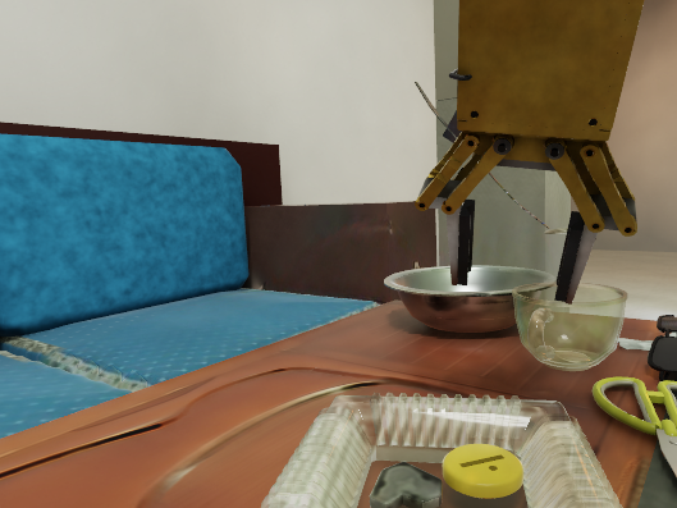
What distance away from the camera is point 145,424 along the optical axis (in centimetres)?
42.7

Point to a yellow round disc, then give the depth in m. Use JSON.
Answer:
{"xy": [476, 480], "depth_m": 0.267}

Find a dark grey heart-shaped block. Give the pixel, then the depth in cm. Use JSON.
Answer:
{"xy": [390, 490], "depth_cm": 27.0}

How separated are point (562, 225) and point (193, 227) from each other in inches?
49.76

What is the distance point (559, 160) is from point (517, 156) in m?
0.024

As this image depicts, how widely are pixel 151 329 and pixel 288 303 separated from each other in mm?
385

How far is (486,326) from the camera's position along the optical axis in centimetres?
59.5

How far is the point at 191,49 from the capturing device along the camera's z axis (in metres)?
2.027

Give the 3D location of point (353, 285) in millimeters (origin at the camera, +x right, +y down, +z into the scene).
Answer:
(53, 105, 1624)

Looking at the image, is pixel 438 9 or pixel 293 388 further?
pixel 438 9

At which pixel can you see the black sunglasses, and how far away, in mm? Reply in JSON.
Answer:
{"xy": [672, 351], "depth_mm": 450}

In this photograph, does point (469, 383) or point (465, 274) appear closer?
point (465, 274)

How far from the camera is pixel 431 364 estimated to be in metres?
0.525

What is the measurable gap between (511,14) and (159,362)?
3.251 feet

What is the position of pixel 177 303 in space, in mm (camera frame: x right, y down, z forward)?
(-493, 155, 1584)

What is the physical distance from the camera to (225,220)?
1763mm

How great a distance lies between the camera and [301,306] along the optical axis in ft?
4.833

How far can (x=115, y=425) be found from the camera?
429mm

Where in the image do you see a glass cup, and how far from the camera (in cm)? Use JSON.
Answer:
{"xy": [585, 347], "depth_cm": 44.6}

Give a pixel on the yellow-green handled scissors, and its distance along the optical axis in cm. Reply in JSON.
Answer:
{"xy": [671, 430], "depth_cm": 32.7}

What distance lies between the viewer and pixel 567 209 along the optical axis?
1757 mm
